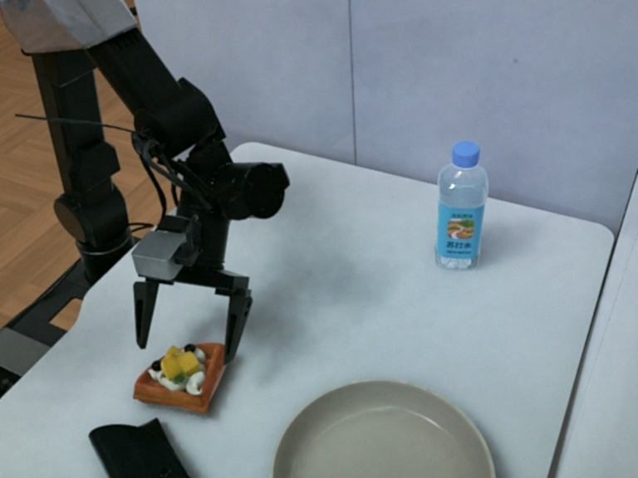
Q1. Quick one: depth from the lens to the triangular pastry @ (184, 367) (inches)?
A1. The z-distance from the camera to the triangular pastry @ (184, 367) is 27.6 in.

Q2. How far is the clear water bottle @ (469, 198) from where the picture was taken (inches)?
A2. Along the camera's viewing axis, the clear water bottle @ (469, 198) is 30.3 in out.

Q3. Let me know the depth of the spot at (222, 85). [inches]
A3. Judging by eye, the spot at (222, 85) is 43.5 in from the camera.

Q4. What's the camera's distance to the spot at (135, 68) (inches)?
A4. The distance from the camera to the spot at (135, 68) is 25.6 in.

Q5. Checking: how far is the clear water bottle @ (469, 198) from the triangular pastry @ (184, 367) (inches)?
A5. From the clear water bottle @ (469, 198) to the triangular pastry @ (184, 367) it is 14.7 in.

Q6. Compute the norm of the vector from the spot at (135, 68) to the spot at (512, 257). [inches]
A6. The distance separating the spot at (135, 68) and the spot at (512, 257) is roughly 20.4 in.

